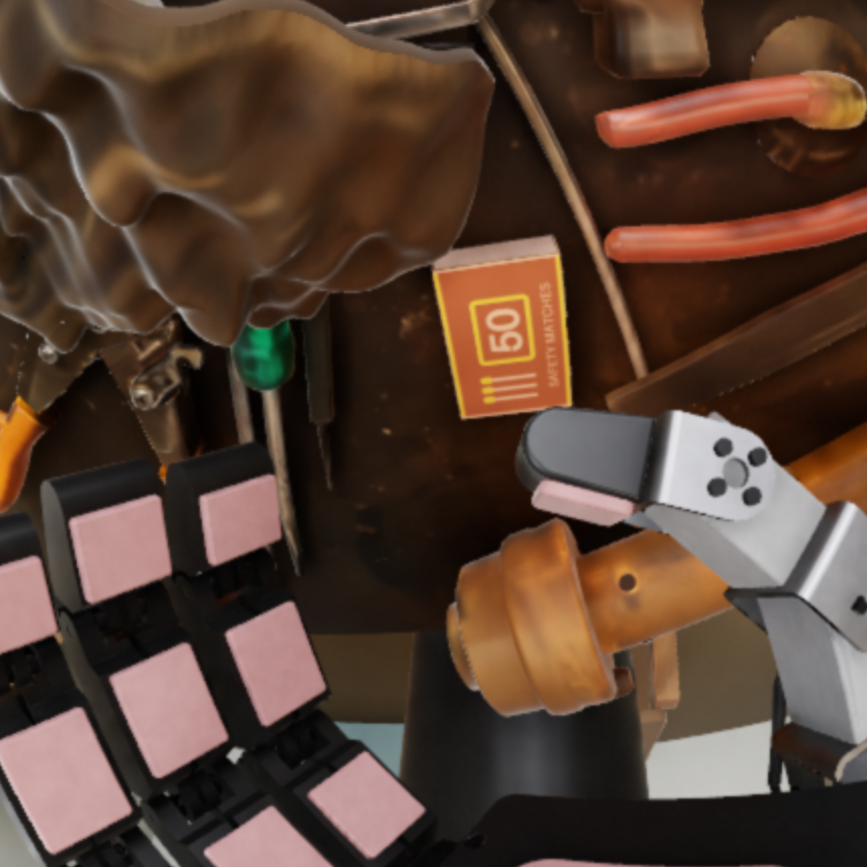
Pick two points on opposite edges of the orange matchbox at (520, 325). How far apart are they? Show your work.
Physical size ≈ 3.9 cm
Opposite edges: (445, 337), (565, 319)
Apparent size = √((565 − 445)² + (337 − 319)²) = 121 px
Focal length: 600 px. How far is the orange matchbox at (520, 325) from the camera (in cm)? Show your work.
Depth = focal length × physical size / apparent size = 600 × 3.9 / 121 = 19.3 cm
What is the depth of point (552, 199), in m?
0.172
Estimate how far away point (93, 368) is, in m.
0.239
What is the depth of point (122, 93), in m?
0.100
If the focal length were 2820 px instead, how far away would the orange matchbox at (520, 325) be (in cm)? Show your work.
Depth = focal length × physical size / apparent size = 2820 × 3.9 / 121 = 90.9 cm
